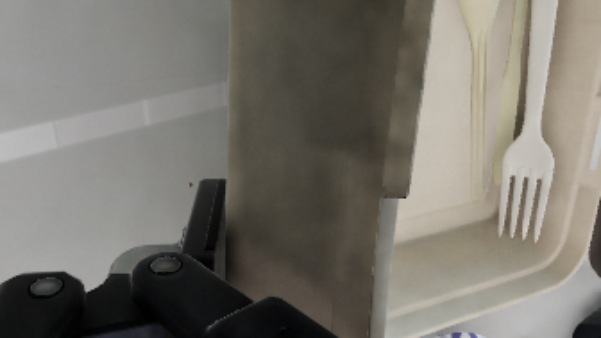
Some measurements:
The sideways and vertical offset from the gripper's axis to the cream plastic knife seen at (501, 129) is 8.7 centimetres to the right and 5.0 centimetres down.
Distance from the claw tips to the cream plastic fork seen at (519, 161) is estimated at 20.3 centimetres.
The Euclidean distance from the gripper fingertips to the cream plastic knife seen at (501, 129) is 20.9 centimetres.
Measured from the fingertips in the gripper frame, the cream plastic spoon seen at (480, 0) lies 6.2 centimetres to the right, 2.1 centimetres up and 16.2 centimetres forward.
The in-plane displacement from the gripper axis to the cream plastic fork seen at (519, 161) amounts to 9.3 centimetres to the right and 6.3 centimetres down.
